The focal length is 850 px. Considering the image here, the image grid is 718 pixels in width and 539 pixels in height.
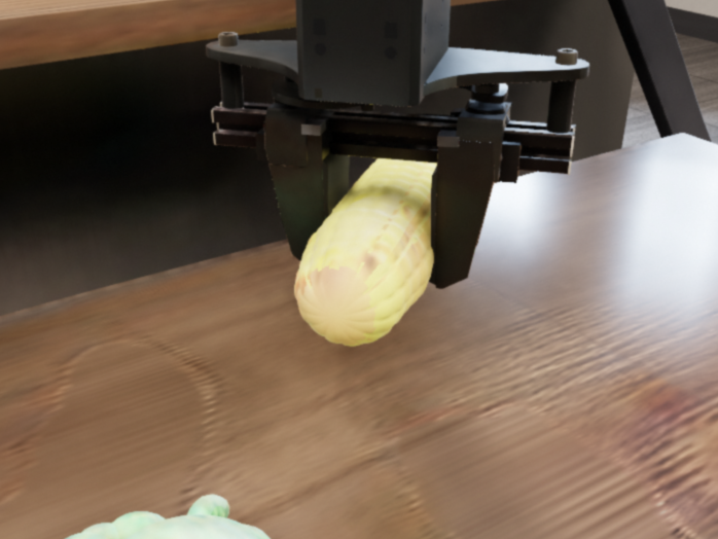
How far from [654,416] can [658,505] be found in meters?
0.04

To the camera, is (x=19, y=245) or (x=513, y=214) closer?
(x=513, y=214)

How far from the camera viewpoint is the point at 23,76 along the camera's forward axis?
43.7cm

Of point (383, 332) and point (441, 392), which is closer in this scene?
point (383, 332)

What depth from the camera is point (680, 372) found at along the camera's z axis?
0.32 metres

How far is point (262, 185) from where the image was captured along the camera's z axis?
54.4 centimetres

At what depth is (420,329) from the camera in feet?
1.11

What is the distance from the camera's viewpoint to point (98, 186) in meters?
0.48

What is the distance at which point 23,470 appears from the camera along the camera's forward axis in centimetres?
26.6

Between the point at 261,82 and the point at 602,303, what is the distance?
0.26 meters

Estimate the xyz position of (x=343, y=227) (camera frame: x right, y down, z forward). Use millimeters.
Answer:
(-4, -11, 217)

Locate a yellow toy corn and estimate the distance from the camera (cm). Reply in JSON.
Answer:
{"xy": [359, 239], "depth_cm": 21.2}

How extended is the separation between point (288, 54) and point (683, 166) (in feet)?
1.12

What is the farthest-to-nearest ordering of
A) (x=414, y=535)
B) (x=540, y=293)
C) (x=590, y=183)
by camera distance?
(x=590, y=183), (x=540, y=293), (x=414, y=535)

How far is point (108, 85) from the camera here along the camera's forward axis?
463mm

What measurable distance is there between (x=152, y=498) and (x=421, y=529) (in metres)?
0.08

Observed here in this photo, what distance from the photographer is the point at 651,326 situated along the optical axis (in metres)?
0.34

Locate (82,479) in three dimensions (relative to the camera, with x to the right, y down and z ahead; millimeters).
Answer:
(-86, 66, 263)
